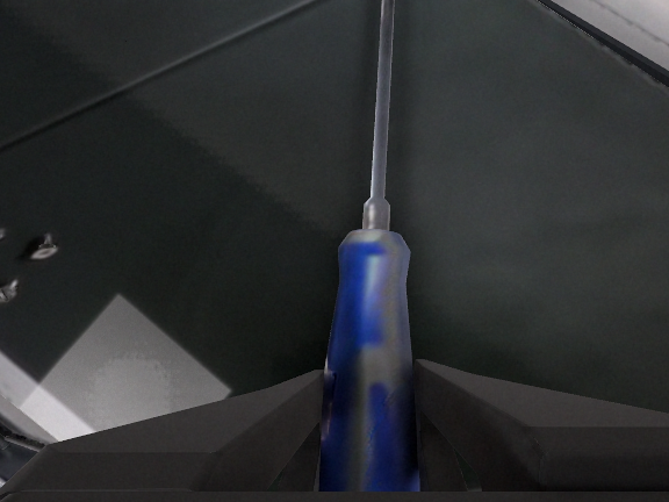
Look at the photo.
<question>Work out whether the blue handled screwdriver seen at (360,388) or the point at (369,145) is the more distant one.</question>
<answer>The point at (369,145).</answer>
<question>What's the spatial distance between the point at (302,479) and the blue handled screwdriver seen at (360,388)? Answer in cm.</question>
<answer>~2.2 centimeters.</answer>
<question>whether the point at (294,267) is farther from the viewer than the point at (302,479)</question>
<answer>Yes.</answer>
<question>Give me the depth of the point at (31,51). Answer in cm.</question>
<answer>~15.3 centimeters.</answer>
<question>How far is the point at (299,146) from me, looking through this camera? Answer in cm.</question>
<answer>~14.2 centimeters.</answer>
